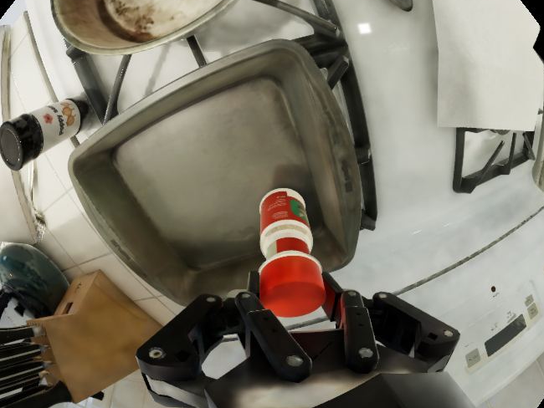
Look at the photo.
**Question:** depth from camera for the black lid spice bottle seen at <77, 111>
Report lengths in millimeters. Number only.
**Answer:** 159

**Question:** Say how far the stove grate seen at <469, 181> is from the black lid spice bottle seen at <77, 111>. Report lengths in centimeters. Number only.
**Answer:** 50.5

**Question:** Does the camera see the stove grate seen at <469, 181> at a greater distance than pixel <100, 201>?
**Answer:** Yes

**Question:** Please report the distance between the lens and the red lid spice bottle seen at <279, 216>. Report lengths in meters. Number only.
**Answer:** 0.182

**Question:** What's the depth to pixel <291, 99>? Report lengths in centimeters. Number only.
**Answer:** 17.0

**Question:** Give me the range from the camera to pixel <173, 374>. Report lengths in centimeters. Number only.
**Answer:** 5.7

